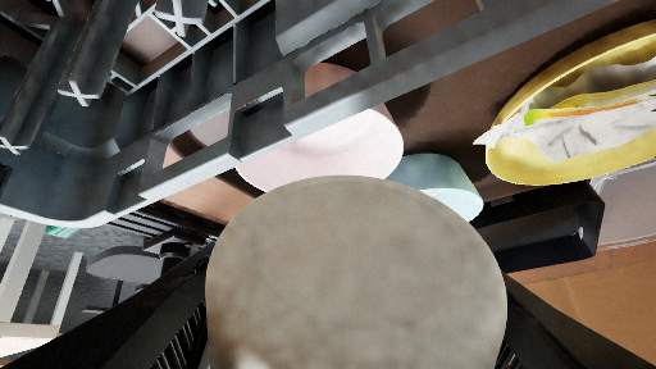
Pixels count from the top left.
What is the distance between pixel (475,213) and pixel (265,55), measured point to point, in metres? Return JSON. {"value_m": 0.265}
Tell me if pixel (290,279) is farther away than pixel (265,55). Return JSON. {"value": false}
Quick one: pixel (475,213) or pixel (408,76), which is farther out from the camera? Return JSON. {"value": "pixel (475,213)"}
